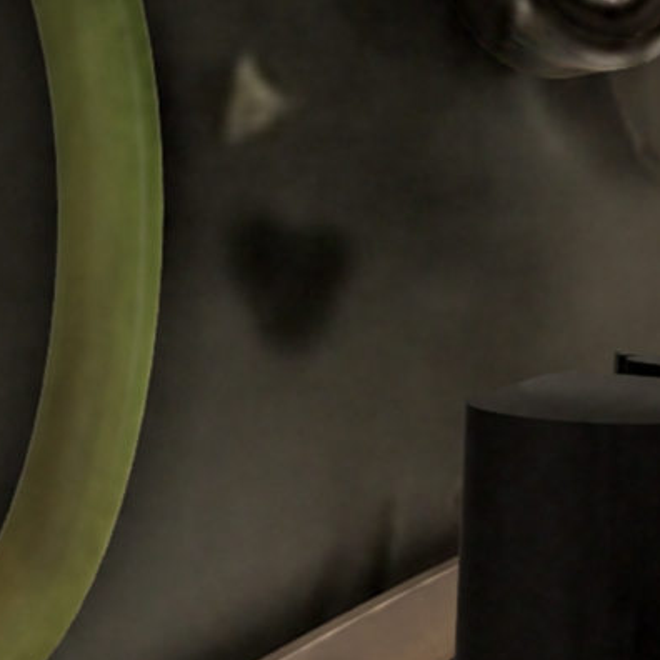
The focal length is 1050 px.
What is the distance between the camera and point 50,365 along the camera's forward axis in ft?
0.30

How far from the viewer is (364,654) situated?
0.360 feet

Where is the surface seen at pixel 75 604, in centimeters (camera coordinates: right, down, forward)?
(-2.2, 2.4, 9.1)

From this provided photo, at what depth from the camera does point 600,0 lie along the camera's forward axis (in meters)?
0.11

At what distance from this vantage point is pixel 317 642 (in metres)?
0.11

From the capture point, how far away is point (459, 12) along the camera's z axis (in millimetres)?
115

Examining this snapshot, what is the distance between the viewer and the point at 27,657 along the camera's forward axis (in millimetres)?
89

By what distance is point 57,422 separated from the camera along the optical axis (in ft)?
0.30

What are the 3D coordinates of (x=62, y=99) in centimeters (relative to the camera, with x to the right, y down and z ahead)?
(-2.2, -1.9, 8.9)

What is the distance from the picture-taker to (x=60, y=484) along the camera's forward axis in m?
0.09

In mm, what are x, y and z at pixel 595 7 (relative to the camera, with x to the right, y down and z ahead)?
(29, -35, 112)

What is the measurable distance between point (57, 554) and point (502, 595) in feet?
0.17

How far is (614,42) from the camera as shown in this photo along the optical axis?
0.11 metres

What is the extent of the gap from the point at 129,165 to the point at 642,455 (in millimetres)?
55
